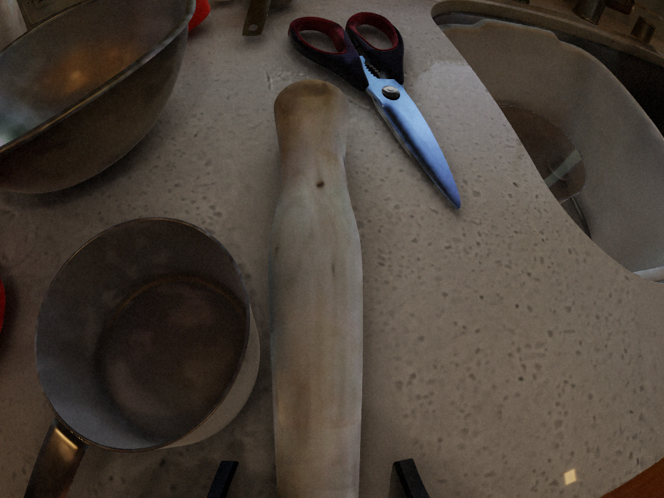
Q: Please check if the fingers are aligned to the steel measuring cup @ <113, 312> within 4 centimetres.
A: No
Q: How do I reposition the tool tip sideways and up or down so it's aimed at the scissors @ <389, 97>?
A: 5.0 centimetres right; 17.4 centimetres up
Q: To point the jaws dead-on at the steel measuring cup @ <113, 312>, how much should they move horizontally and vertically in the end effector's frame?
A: 9.8 centimetres left; 4.9 centimetres up
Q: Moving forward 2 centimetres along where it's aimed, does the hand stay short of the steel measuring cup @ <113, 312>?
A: Yes
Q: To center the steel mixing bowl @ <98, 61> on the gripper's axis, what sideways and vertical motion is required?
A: 18.3 centimetres left; 23.6 centimetres up
